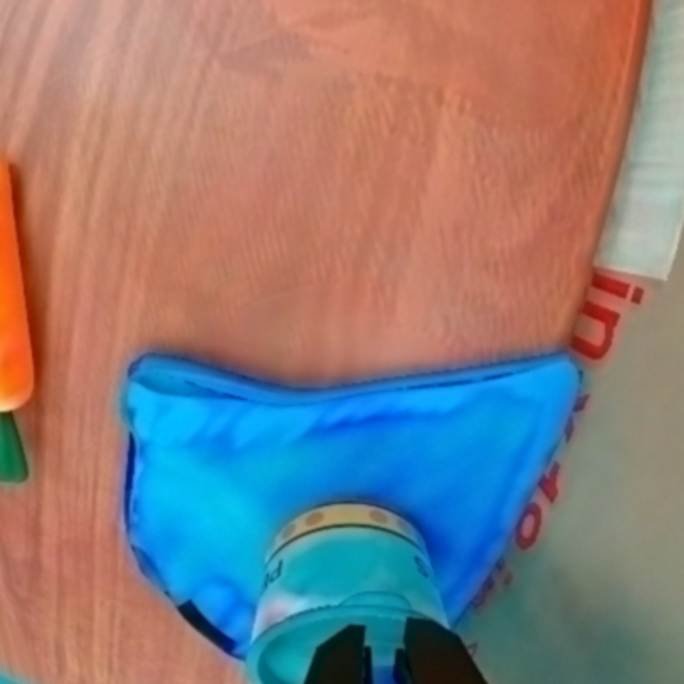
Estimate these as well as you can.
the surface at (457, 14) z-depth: 5.3 inches
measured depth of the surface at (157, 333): 6.5 inches
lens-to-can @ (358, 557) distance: 5.4 inches
